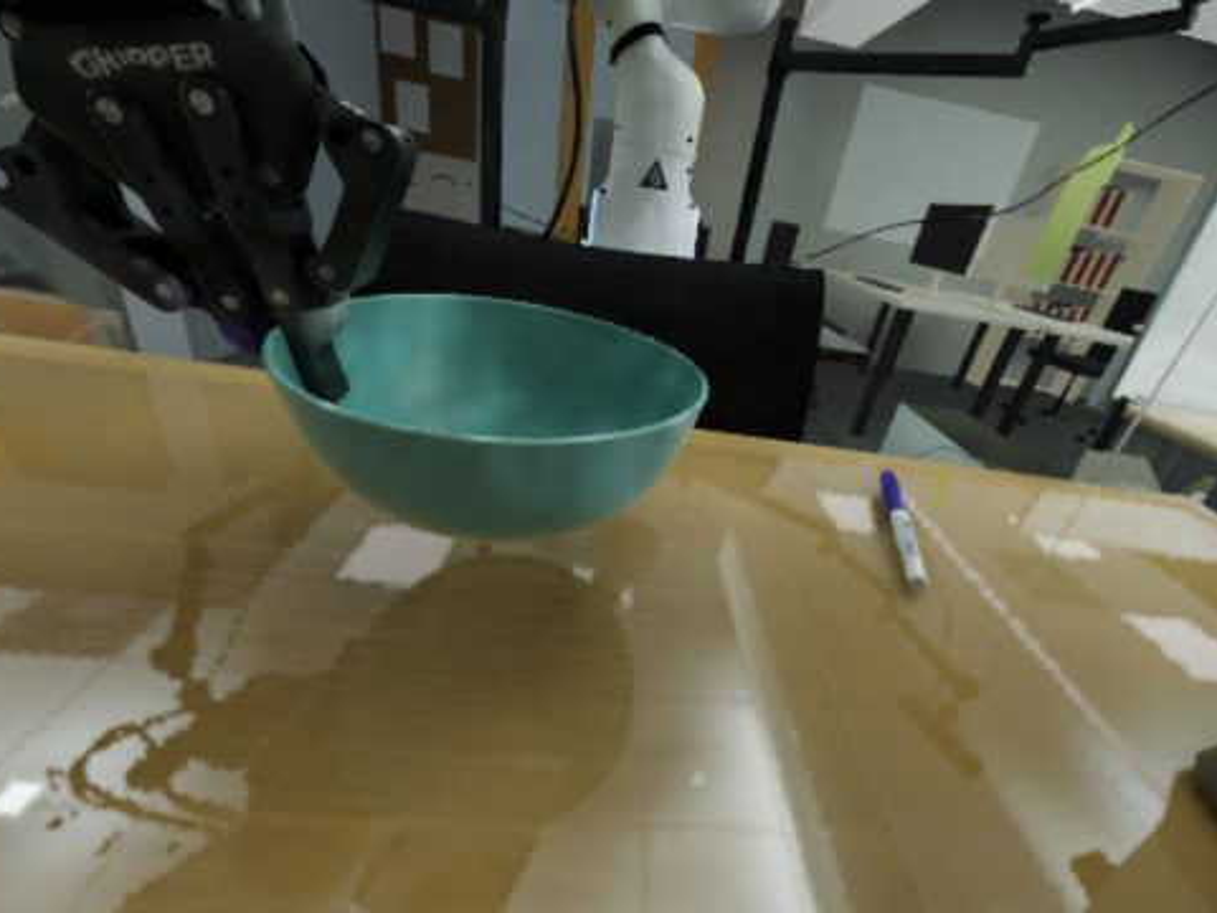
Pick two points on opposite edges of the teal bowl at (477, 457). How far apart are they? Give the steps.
Physical size ≈ 13.1 cm
Opposite edges: (274, 390), (681, 448)
Apparent size = √((681 - 274)² + (448 - 390)²) = 411 px
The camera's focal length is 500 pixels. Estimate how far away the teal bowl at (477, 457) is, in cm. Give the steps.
Depth = focal length · physical size / apparent size = 500 · 13.1 / 411 = 15.9 cm
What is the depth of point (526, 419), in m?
0.291
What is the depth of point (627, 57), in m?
0.600
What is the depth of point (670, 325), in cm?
51.8
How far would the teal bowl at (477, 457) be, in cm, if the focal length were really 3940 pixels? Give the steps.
Depth = focal length · physical size / apparent size = 3940 · 13.1 / 411 = 125.6 cm
